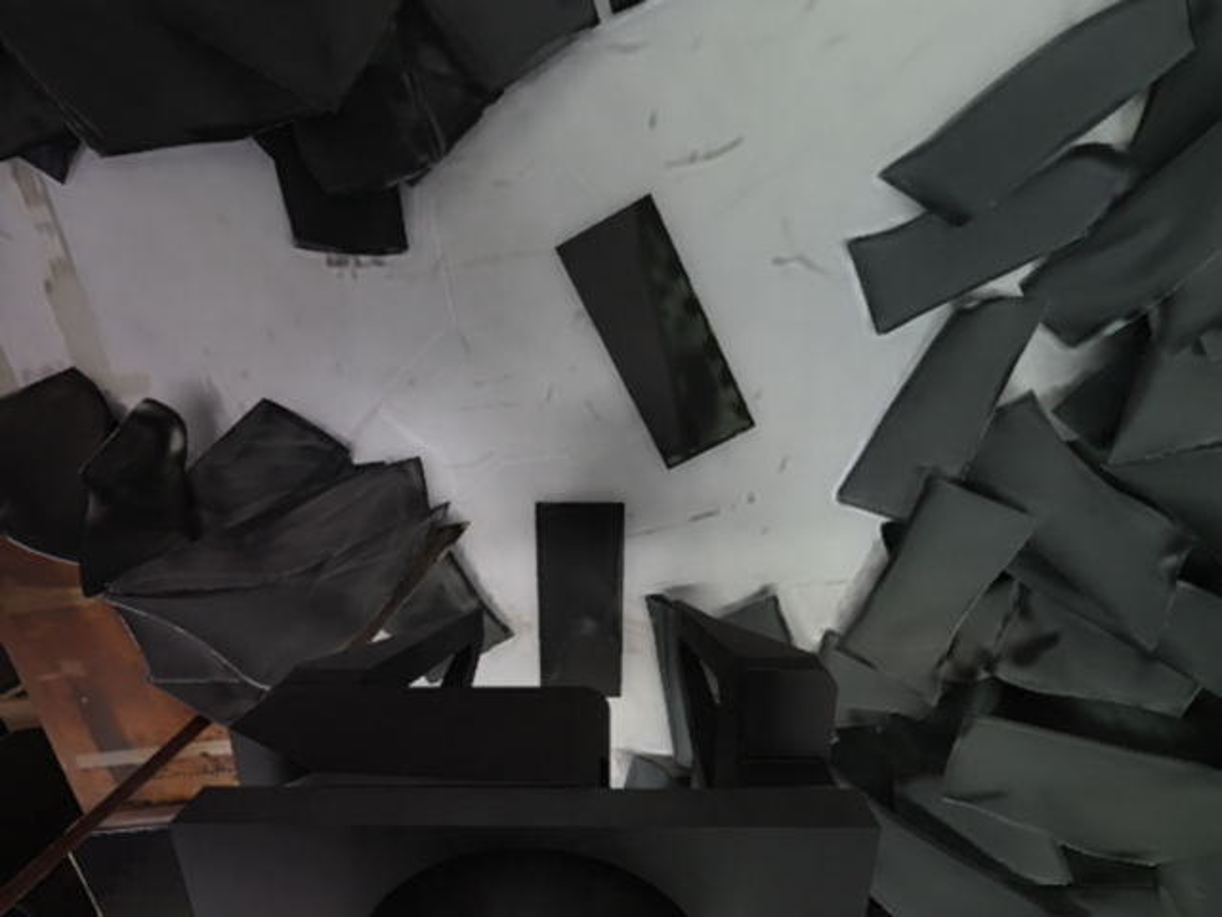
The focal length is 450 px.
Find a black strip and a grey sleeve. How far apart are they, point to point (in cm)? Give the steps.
Black strip: at (594, 595), depth ≈ 23.9 cm
Grey sleeve: at (1030, 136), depth ≈ 18.1 cm
Gap across the image ≈ 26.9 cm
Depth gap = 23.9 - 18.1 = 5.8 cm
Distance = √(gap across the image² + depth gap²) = √(26.9² + 5.8²) = 27.5 cm
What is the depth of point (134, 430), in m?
0.19
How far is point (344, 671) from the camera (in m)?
0.10
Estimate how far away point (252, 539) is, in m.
0.20
